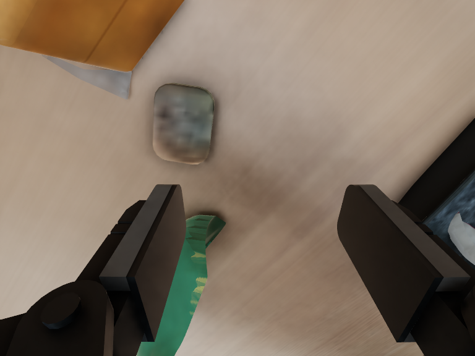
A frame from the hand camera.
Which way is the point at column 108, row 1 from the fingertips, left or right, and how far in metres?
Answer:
0.065 to the left
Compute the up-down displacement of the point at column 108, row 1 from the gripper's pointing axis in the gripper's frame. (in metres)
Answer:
0.066 up
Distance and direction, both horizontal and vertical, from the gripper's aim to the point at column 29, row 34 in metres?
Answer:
0.089 to the left; 0.053 up
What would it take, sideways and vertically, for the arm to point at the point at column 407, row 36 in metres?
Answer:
0.102 to the right; 0.055 up
